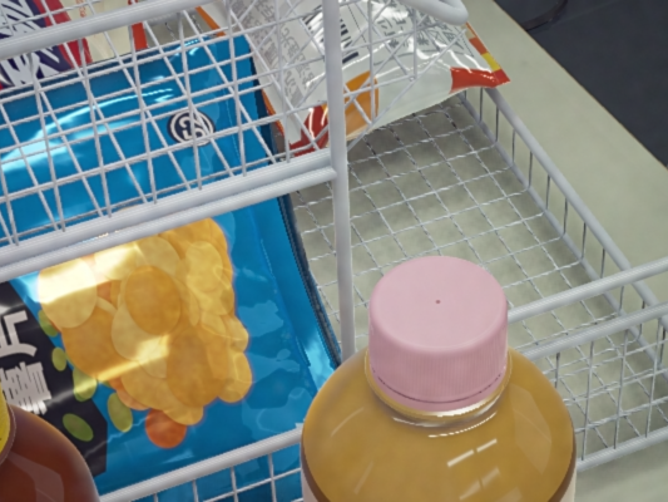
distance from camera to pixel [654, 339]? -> Approx. 60.0 cm
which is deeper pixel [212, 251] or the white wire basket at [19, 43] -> Pixel [212, 251]
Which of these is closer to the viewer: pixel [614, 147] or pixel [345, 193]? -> Pixel [345, 193]
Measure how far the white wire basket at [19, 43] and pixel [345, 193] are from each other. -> Approx. 9.2 cm
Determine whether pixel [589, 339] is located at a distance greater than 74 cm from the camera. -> No
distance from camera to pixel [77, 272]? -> Approx. 49.7 cm
